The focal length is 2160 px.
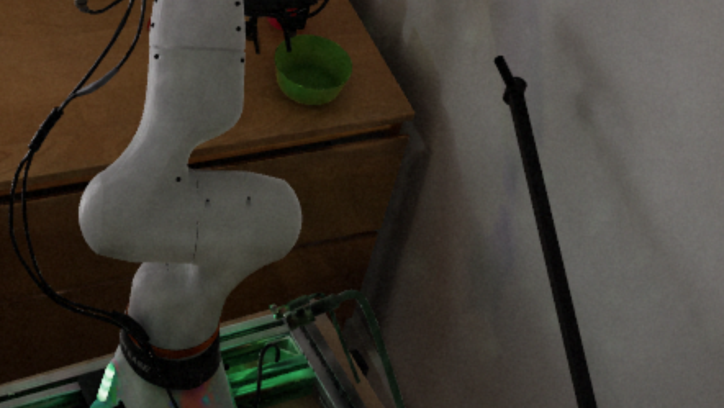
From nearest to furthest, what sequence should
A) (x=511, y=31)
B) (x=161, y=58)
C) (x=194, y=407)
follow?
1. (x=161, y=58)
2. (x=194, y=407)
3. (x=511, y=31)

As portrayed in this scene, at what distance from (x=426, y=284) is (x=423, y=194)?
6.15 inches

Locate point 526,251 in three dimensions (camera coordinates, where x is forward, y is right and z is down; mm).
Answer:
(3122, 238, 69)

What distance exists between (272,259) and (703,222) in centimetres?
54.0

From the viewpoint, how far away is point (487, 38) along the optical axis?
122.35 inches

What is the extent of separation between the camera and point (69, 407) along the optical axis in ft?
9.028

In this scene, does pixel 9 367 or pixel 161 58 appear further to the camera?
pixel 9 367

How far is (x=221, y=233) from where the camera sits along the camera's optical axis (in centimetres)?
246.8

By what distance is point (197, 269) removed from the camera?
253.2cm

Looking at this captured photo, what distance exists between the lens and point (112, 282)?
3302 millimetres

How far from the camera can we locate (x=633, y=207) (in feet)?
9.195

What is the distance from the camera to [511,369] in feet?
10.653

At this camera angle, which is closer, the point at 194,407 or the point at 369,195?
the point at 194,407

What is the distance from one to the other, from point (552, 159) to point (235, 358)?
52.4 centimetres

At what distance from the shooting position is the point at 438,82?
329.6 cm

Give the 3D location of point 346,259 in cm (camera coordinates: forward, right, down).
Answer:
(349.9, -2.5, 9.0)

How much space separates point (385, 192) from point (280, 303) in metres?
0.274
